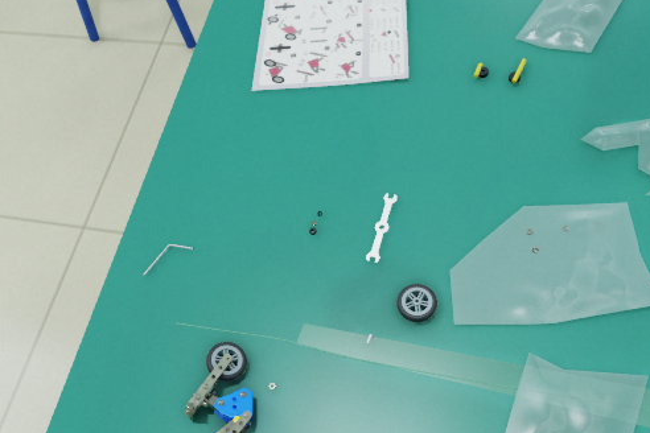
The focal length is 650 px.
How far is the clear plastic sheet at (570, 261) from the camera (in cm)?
56.2
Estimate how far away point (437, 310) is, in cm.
57.3
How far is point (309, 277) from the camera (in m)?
0.604
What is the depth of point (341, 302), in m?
0.588
